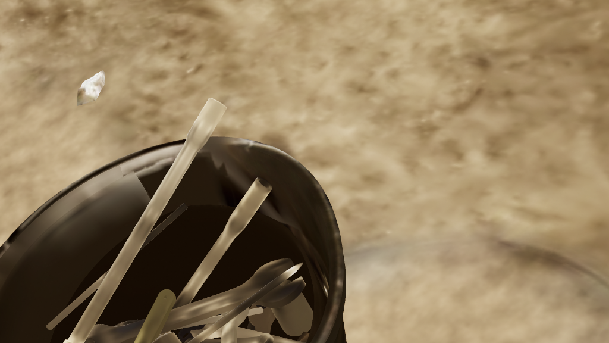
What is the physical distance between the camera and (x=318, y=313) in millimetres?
1945

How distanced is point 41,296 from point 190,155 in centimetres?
18.5

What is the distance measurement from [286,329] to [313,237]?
89 millimetres

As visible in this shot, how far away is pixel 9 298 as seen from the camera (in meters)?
2.035

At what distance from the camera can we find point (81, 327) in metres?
2.002

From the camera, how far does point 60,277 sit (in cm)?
207.6

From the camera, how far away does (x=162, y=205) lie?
2.016m

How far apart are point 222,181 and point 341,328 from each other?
18.9 cm

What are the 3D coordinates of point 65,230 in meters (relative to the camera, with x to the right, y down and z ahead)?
(-0.207, 0.051, 2.063)

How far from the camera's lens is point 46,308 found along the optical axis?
206.9 centimetres

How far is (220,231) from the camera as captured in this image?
2.075 m

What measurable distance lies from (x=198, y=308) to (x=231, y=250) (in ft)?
0.298

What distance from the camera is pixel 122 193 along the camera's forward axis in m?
2.067

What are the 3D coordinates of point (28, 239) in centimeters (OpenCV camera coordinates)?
(-23.7, 5.8, 204.1)

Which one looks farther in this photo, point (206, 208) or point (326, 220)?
point (206, 208)
